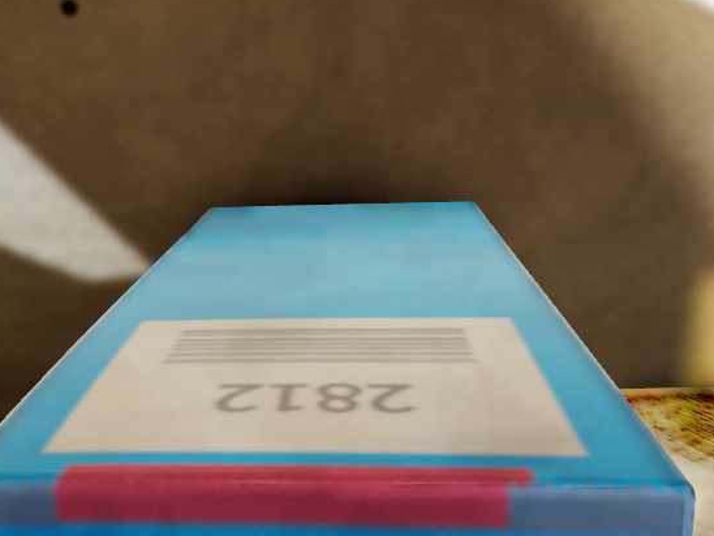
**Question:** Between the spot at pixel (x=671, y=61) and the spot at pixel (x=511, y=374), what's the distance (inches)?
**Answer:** 5.4 in

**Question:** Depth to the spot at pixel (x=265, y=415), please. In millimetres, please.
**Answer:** 82 mm

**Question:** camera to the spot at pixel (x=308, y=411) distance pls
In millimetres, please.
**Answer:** 83 mm

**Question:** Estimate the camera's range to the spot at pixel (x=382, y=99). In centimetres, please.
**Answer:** 20.3 cm

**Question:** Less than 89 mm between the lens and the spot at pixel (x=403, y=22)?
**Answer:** No

